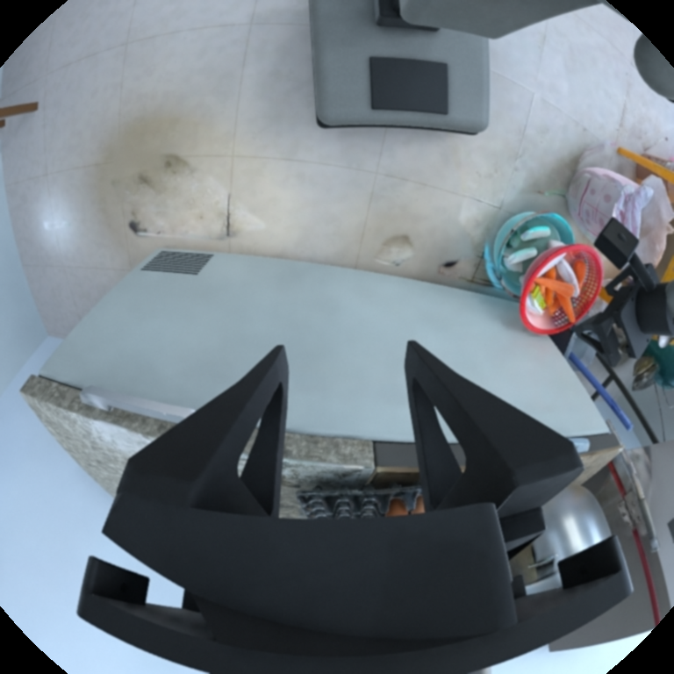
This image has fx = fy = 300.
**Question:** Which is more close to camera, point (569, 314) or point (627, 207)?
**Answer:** point (627, 207)

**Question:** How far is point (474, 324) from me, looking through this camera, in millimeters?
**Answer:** 891

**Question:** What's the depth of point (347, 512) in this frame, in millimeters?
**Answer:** 490

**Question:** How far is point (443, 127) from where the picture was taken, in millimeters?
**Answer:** 621

